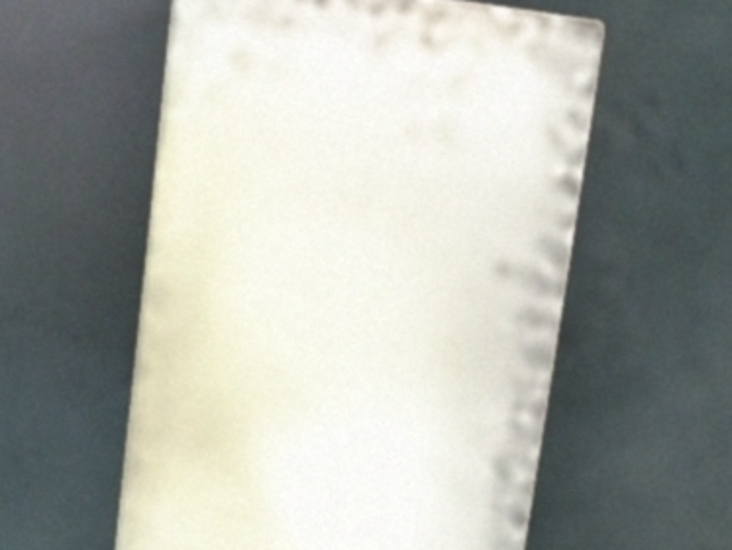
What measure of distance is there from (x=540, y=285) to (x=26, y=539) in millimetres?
120

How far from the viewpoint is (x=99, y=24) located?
0.232 meters

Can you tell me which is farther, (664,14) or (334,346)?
(664,14)

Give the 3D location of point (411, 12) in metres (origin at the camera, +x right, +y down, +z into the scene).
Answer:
(0.006, -0.036, 0.179)

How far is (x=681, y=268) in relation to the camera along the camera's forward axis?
239mm

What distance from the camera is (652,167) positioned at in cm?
23.5

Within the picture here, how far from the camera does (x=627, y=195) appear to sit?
0.775 ft

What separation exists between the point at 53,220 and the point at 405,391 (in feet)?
0.272

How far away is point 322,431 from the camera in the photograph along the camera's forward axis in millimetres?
192

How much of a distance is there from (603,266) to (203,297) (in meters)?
0.083

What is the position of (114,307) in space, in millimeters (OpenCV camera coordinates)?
(-46, 6, 242)

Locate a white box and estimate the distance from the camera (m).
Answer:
[387, 205], 0.185 m

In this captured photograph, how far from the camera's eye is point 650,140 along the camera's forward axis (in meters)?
0.234

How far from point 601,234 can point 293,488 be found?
0.078 meters

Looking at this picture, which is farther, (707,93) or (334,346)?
(707,93)

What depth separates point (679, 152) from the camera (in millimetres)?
234

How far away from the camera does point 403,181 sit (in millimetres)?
184
